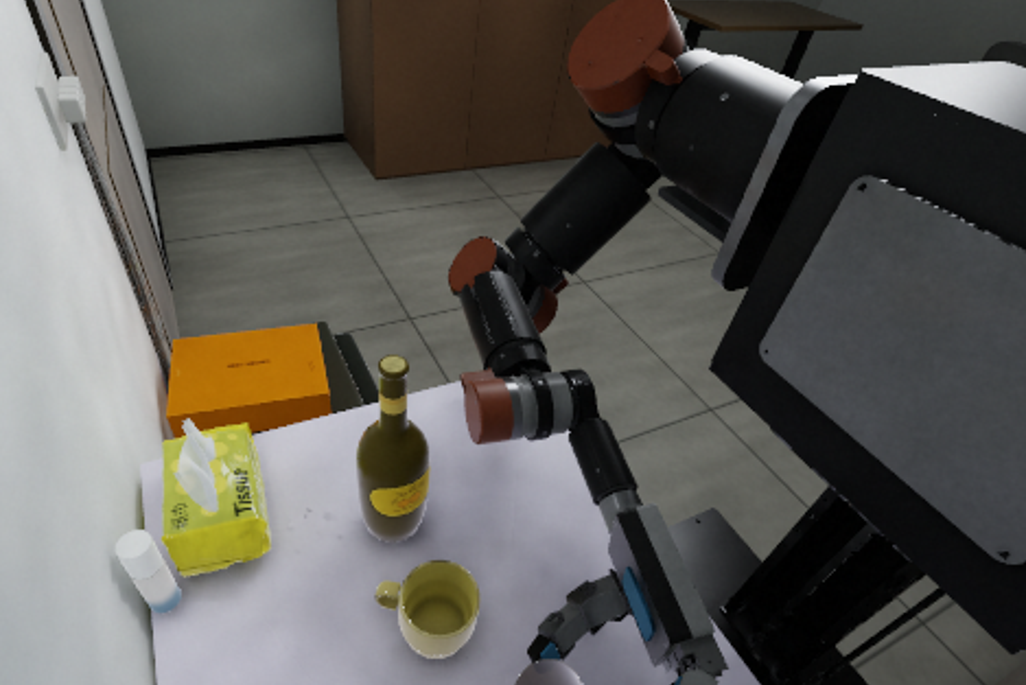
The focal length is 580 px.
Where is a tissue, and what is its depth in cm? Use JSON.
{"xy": [193, 449], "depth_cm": 61.5}
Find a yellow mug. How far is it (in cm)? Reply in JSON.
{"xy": [442, 627], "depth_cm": 64.7}
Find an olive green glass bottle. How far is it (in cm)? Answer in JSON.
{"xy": [379, 486], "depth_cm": 63.2}
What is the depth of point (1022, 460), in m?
0.358
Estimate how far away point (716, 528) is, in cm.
121.4
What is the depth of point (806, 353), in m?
0.475
